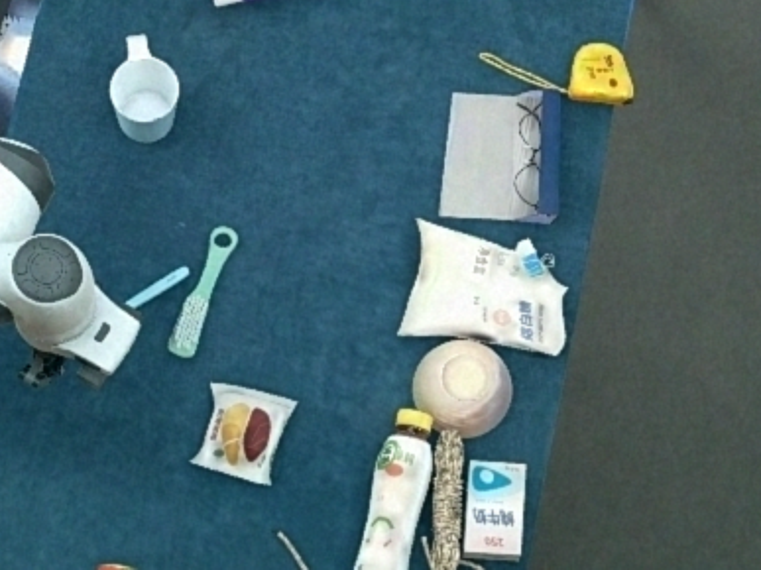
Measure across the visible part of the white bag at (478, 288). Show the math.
Actual span ~ 17.1 cm
Edges: (417, 278), (562, 303)
Span in pixels = sqrt((562 - 417)**2 + (303 - 278)**2) = 147 px
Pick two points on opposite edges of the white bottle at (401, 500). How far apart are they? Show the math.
Actual span ~ 5.8 cm
Edges: (371, 495), (422, 505)
Span in pixels = sqrt((422 - 371)**2 + (505 - 495)**2) = 52 px
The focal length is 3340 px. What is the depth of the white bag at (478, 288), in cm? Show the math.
Depth = focal length * actual span / span in pixels = 3340 * 17.1 / 147 = 388.5 cm
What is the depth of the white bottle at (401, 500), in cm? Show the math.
Depth = focal length * actual span / span in pixels = 3340 * 5.8 / 52 = 372.5 cm
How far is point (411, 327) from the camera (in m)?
3.889
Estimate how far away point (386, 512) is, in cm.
377.5
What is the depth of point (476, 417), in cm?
382.9
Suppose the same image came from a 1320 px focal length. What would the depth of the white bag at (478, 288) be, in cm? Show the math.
Depth = focal length * actual span / span in pixels = 1320 * 17.1 / 147 = 153.6 cm
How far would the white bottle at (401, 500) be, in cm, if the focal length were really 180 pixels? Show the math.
Depth = focal length * actual span / span in pixels = 180 * 5.8 / 52 = 20.1 cm
